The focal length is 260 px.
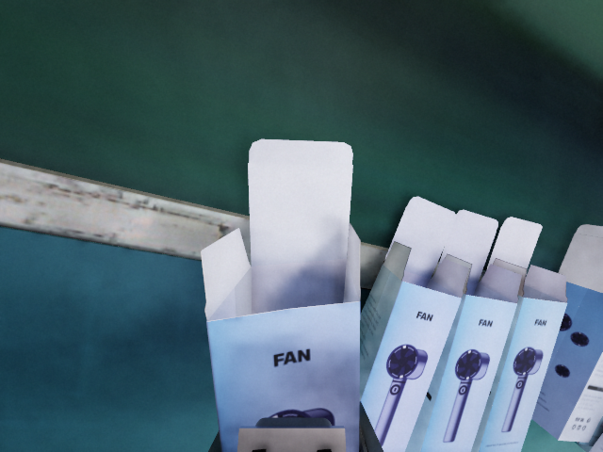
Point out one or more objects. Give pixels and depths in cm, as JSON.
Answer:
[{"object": "carton", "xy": [313, 309], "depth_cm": 10.0}]

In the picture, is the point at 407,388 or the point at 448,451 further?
the point at 448,451

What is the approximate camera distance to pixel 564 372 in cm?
27.4

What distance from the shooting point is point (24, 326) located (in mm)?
172

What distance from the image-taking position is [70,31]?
0.16 meters

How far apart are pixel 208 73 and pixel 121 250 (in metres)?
0.14

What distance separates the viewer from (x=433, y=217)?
0.24 m

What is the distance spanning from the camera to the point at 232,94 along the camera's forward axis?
189mm

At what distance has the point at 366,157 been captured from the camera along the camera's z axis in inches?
8.89

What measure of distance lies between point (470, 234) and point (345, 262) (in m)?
0.17

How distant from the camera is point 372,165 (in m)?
0.23

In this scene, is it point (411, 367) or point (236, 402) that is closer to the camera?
point (236, 402)

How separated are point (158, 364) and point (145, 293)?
6.1 cm

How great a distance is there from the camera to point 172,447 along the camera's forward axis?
0.22 m

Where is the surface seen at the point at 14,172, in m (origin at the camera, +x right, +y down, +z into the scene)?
(-0.174, -0.032, 0.155)

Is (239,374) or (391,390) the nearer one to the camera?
(239,374)

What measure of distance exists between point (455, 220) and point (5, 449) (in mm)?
404

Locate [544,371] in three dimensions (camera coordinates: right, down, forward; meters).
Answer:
(0.230, 0.138, 0.242)
